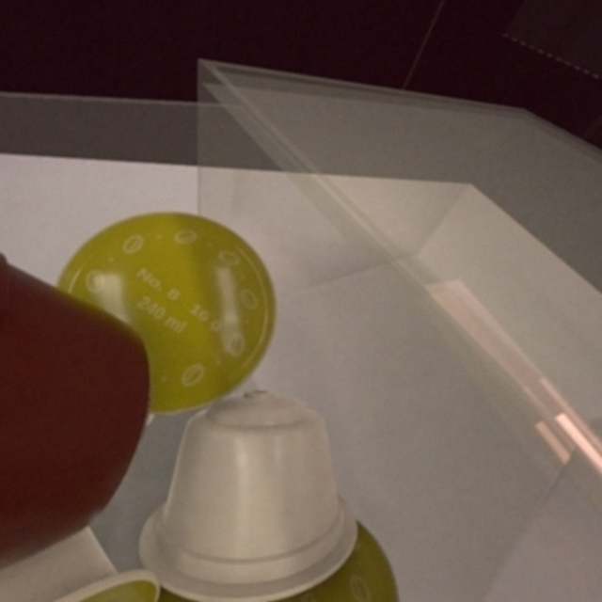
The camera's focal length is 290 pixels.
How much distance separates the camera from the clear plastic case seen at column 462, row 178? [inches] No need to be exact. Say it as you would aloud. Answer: Three inches
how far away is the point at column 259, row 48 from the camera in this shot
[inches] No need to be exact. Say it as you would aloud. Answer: Thirty-seven inches
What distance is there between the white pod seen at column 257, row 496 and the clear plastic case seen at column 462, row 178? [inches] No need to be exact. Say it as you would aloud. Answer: Three inches
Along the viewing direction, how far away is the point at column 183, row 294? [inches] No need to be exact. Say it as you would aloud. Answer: Three inches
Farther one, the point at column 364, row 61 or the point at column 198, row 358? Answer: The point at column 364, row 61
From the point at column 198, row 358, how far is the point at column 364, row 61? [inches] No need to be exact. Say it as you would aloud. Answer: Fifty inches
